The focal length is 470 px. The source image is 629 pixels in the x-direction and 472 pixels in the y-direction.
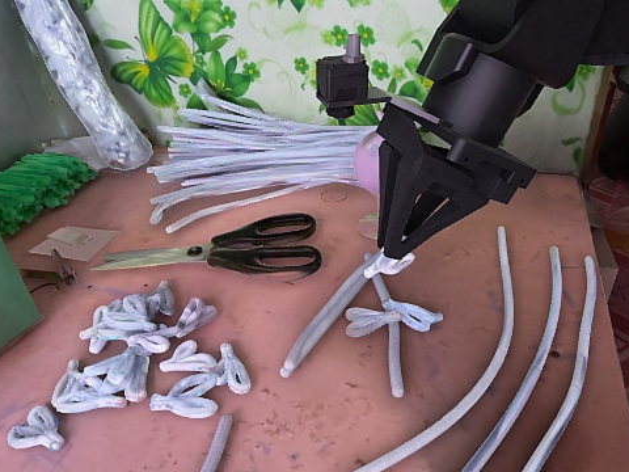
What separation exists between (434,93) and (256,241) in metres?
0.22

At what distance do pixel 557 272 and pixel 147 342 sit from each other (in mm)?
325

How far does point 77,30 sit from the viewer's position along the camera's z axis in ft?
1.99

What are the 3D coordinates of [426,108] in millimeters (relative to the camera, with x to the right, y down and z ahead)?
(72, -82, 301)

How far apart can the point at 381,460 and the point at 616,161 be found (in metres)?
1.48

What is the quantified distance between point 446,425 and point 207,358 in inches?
6.40

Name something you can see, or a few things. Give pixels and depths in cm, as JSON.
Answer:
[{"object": "black handled scissors", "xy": [218, 249], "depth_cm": 43.3}, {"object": "short green craft stems", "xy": [46, 181], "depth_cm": 54.9}, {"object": "pale craft stem", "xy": [389, 462], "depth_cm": 25.4}]

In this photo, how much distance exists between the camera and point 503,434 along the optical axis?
265mm

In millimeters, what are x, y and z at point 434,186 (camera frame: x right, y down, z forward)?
(79, -32, 309)

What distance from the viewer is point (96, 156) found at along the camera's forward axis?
676mm

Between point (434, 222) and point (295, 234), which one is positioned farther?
point (295, 234)

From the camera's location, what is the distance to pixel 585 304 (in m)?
0.35

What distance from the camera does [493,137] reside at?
0.29 metres

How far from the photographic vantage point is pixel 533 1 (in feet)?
0.81

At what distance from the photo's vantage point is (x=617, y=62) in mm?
293

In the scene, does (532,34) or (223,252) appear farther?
(223,252)

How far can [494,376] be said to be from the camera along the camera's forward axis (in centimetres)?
30.1

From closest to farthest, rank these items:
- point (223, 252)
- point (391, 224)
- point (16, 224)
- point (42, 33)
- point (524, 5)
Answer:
point (524, 5) < point (391, 224) < point (223, 252) < point (16, 224) < point (42, 33)
